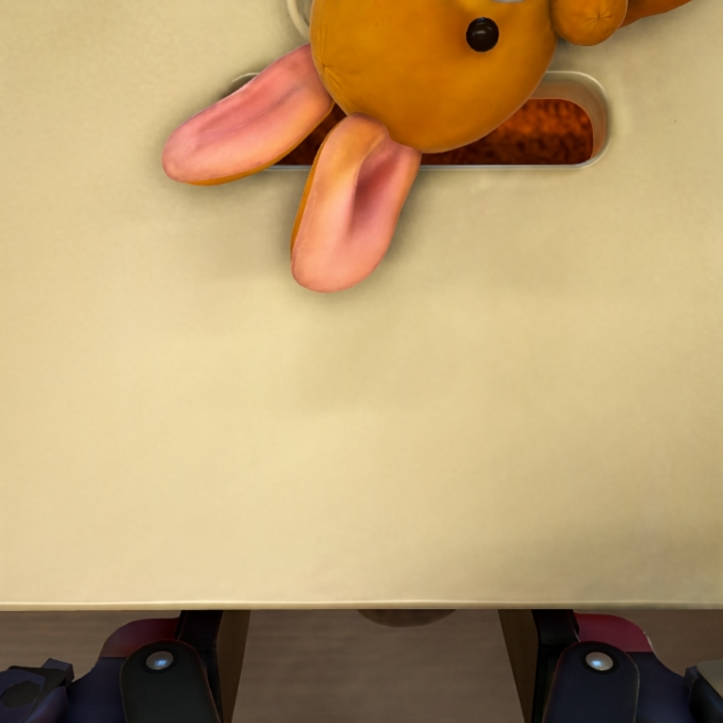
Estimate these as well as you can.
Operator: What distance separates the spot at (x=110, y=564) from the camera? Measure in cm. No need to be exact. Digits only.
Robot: 13
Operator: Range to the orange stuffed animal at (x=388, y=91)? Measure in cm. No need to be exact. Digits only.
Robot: 11
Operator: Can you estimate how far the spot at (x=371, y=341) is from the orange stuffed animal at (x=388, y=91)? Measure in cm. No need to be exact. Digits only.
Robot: 4
